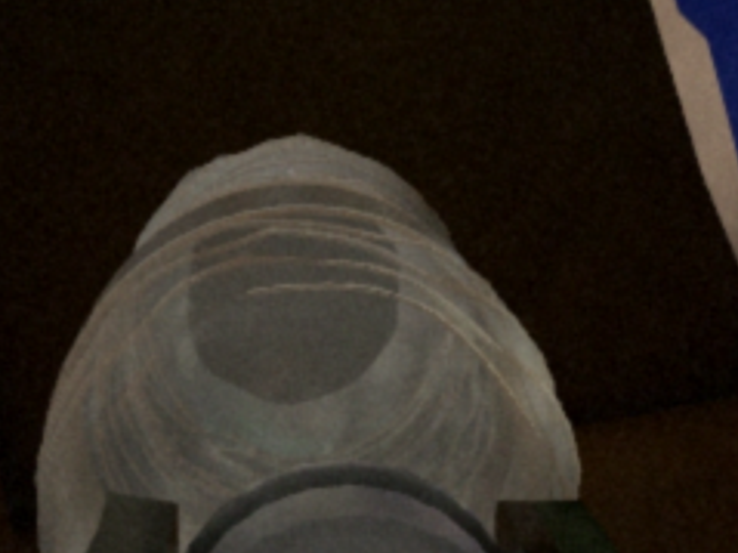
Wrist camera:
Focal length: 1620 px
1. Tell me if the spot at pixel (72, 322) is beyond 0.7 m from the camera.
No
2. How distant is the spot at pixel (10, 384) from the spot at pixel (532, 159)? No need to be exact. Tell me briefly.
Somewhere around 0.12 m.
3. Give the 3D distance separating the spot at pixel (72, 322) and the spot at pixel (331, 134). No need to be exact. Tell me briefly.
Roughly 0.07 m.
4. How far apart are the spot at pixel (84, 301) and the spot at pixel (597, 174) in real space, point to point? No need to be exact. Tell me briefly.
0.11 m
